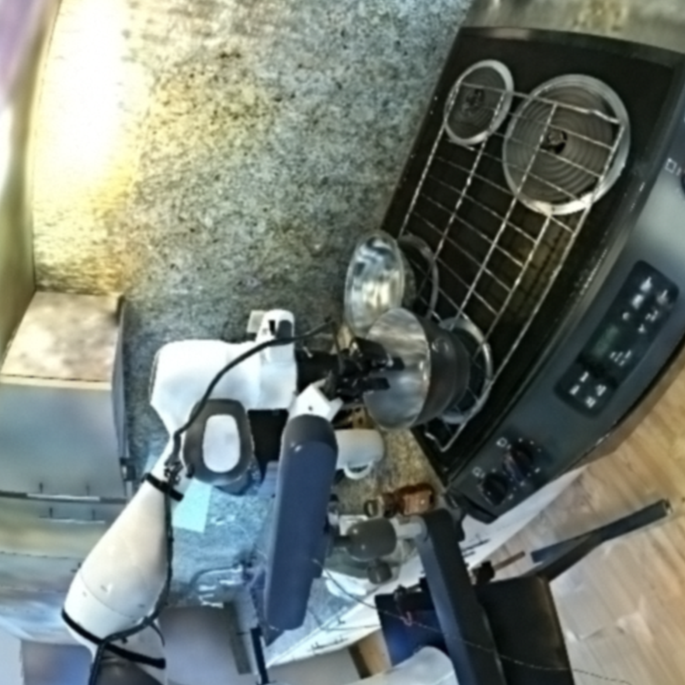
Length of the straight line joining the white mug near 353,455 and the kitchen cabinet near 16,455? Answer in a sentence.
The Euclidean distance from the white mug near 353,455 to the kitchen cabinet near 16,455 measures 745 mm.
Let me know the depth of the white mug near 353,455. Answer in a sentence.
The range from the camera to the white mug near 353,455 is 835 mm.
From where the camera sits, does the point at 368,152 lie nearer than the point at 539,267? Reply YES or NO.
NO
